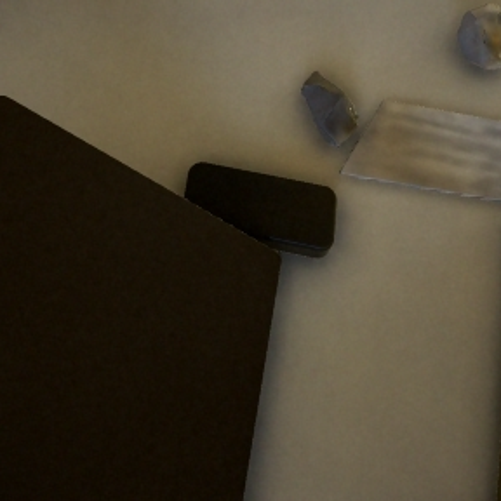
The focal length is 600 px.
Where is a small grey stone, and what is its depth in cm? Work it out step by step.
Pixel: (334, 117)
Edges: (313, 117), (347, 96)
Apparent size = √((347 - 313)² + (117 - 96)²) = 40 px
Physical size ≈ 2.3 cm
Depth = focal length × physical size / apparent size = 600 × 2.3 / 40 = 34.5 cm
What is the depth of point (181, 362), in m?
0.256
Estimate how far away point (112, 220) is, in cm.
24.3
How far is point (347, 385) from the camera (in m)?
0.307
